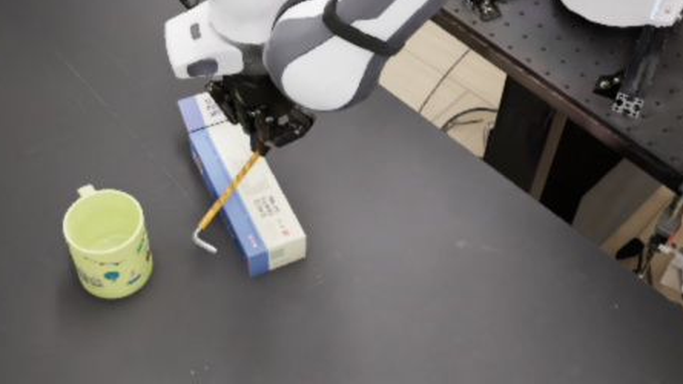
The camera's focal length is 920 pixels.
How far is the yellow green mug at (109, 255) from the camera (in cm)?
105.8
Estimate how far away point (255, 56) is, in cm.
88.1
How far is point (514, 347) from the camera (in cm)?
103.3
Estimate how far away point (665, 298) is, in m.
1.08
